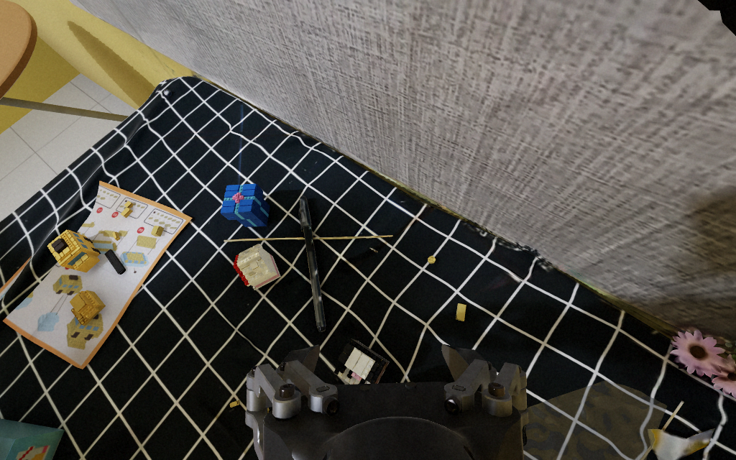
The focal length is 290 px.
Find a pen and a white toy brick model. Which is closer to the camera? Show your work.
Pen: pixel (308, 231), depth ≈ 32.9 cm
White toy brick model: pixel (263, 266), depth ≈ 29.5 cm
Depths: 29.5 < 32.9
Answer: white toy brick model
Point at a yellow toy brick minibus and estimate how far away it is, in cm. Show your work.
Pixel: (65, 246)
Opposite edges: (61, 234), (89, 270)
Apparent span = sqrt((89 - 61)^2 + (270 - 234)^2) = 46 px
True span ≈ 5.2 cm
Depth = focal length * true span / apparent span = 290 * 5.2 / 46 = 32.8 cm
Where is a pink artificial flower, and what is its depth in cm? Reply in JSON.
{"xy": [704, 351], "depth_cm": 23.7}
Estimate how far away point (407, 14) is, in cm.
17.4
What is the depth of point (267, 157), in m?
0.40
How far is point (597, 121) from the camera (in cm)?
15.6
